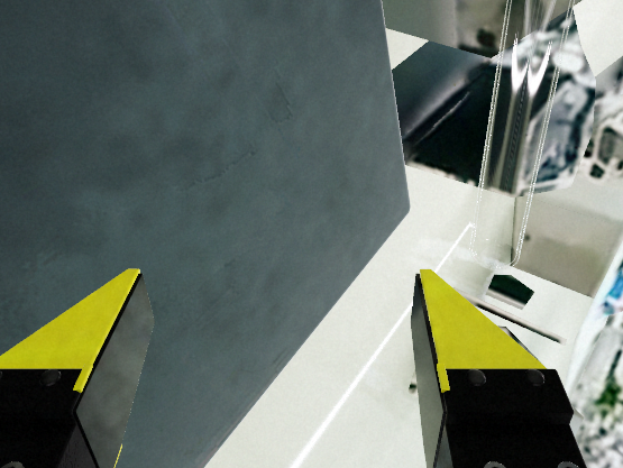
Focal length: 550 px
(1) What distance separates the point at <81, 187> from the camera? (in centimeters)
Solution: Seen from the camera, the point at <81, 187> lies at a depth of 29.6 cm.
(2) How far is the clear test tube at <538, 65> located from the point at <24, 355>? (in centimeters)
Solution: The distance of the clear test tube at <538, 65> from the point at <24, 355> is about 16.3 cm.
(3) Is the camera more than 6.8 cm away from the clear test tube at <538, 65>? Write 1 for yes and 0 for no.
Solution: 1
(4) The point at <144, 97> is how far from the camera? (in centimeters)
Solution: The point at <144, 97> sits 30.5 cm from the camera.
